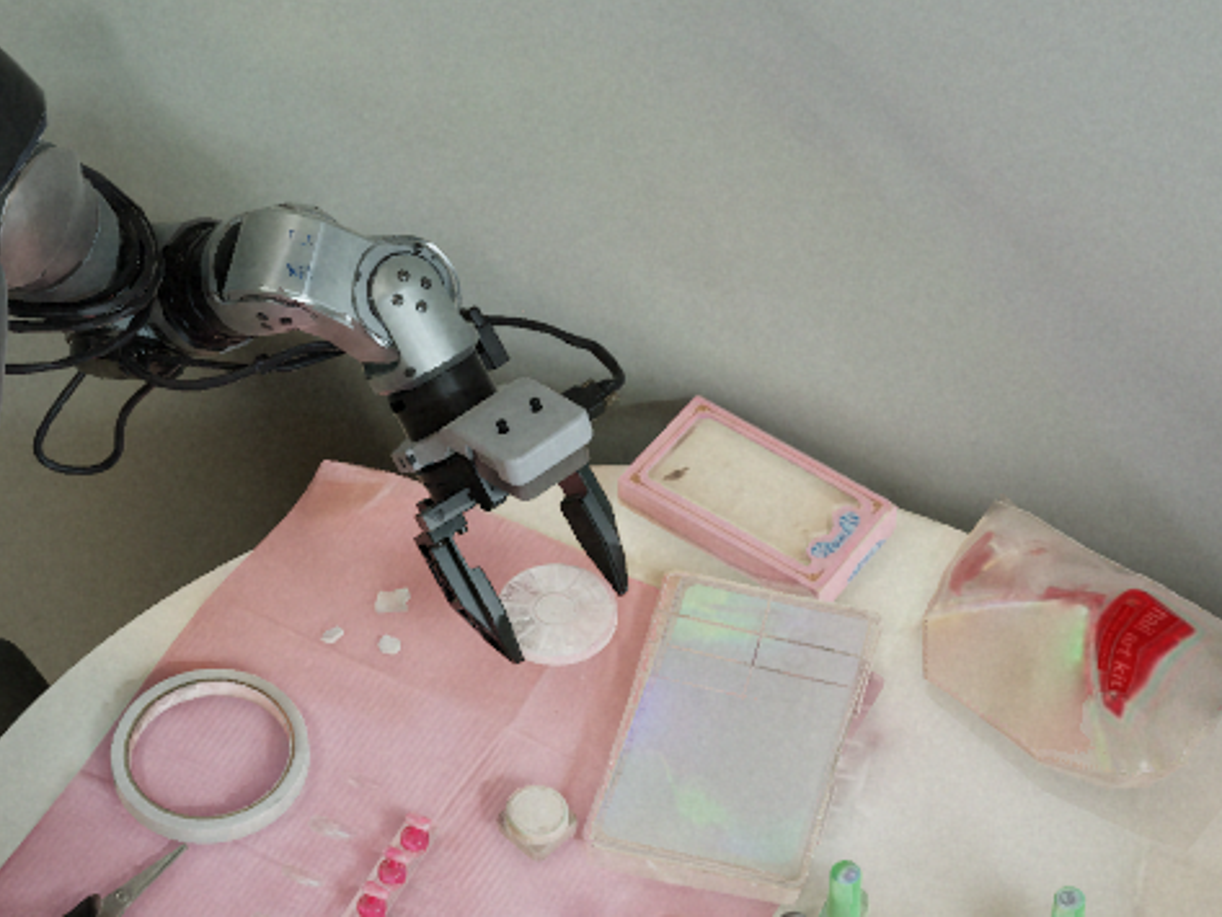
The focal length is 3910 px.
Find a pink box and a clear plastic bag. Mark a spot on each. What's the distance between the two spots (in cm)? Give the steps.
Pink box: pixel (737, 497), depth ≈ 198.1 cm
Clear plastic bag: pixel (1094, 634), depth ≈ 187.3 cm
Gap in the image plane ≈ 17.7 cm
Depth gap = 198.1 − 187.3 = 10.8 cm
Total distance = √(gap in the image plane² + depth gap²) = √(17.7² + 10.8²) = 20.7 cm
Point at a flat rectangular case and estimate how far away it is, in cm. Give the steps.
Location: (737, 814)
Edge pixels: (625, 706), (836, 768)
Apparent size = √((836 − 625)² + (768 − 706)²) = 220 px
Physical size ≈ 10.9 cm
Depth = focal length × physical size ÷ apparent size = 3910 × 10.9 ÷ 220 = 193.7 cm
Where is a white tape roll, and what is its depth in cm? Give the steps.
Location: (300, 755)
Edge pixels: (111, 756), (309, 756)
Apparent size = 309 − 111 = 198 px
Physical size ≈ 9.6 cm
Depth = focal length × physical size ÷ apparent size = 3910 × 9.6 ÷ 198 = 189.6 cm
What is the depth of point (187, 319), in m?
1.892
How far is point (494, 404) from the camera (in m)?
1.828
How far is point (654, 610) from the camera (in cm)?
193.0
